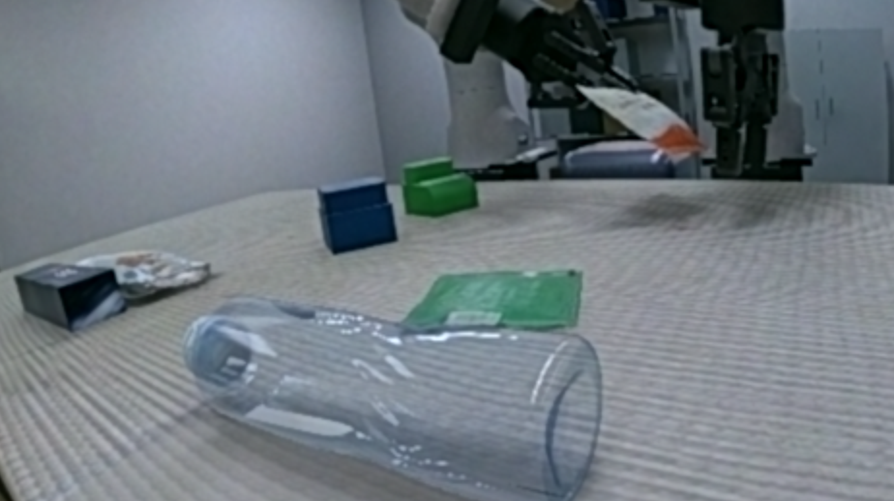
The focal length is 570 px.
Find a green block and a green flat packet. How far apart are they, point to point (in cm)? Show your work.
Green block: pixel (459, 192), depth ≈ 63.9 cm
Green flat packet: pixel (476, 306), depth ≈ 32.5 cm
Gap across the image ≈ 10.6 cm
Depth gap = 63.9 − 32.5 = 31.4 cm
Straight-line distance = √(gap across the image² + depth gap²) = √(10.6² + 31.4²) = 33.1 cm
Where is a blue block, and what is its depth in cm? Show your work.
Position in the image: (343, 209)
Edge pixels: (321, 222), (392, 207)
Apparent size = √((392 − 321)² + (222 − 207)²) = 73 px
True size ≈ 6.7 cm
Distance = focal length × true size ÷ apparent size = 570 × 6.7 ÷ 73 = 52.3 cm
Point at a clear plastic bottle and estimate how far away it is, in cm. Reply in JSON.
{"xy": [447, 405], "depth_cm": 14.8}
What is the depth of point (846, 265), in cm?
30.5
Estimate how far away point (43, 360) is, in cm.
33.6
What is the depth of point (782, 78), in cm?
69.9
